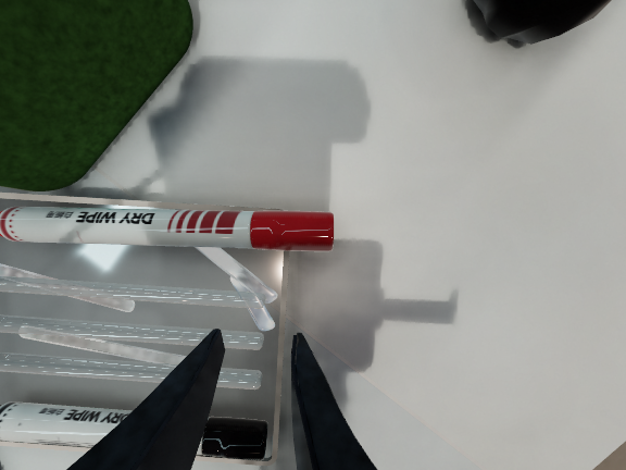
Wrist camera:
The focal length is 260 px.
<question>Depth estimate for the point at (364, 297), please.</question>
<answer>The depth is 13.1 cm.</answer>
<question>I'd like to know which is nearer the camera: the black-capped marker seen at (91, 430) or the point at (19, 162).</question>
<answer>The point at (19, 162) is the nearer one.</answer>
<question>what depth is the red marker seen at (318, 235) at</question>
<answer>It's about 9.3 cm away.</answer>
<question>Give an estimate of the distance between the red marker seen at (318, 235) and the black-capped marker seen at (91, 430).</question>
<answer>Straight line: 13.9 cm.</answer>
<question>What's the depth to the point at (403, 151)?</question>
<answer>Somewhere near 12.3 cm.</answer>
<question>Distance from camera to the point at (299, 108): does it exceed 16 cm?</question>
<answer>No</answer>
